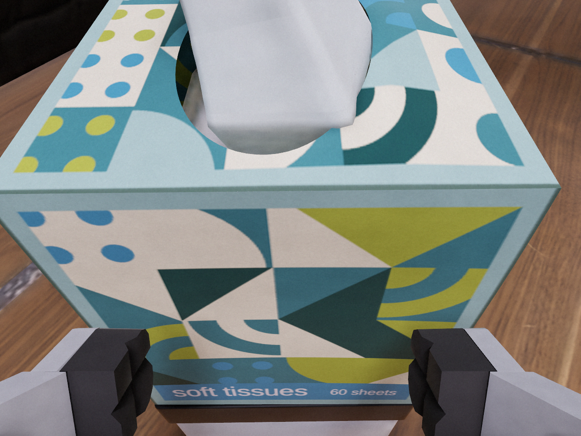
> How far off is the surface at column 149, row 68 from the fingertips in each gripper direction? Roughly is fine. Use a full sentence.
The move that takes the tool tip to the surface at column 149, row 68, in its own frame, is 0.03 m to the left, 0.06 m up and 0.03 m forward.
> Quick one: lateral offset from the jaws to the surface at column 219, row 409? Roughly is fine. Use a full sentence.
The arm's lateral step to align the jaws with the surface at column 219, row 409 is 0.03 m to the left.
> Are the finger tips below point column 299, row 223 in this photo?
Yes.
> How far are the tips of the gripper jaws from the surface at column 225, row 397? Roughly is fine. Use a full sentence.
The surface at column 225, row 397 is located 0.09 m from the end effector's fingertips.
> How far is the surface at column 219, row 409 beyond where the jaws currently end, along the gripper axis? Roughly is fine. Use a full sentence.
The surface at column 219, row 409 lies ahead of the gripper tips, along the gripper axis, by 0.07 m.
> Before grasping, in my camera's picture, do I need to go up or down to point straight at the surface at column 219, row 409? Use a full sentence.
From the wrist cam's viewpoint, getting the tool on the surface at column 219, row 409 means going down.
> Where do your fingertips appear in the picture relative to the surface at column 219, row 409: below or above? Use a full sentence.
In the picture, the fingertips are above the surface at column 219, row 409.
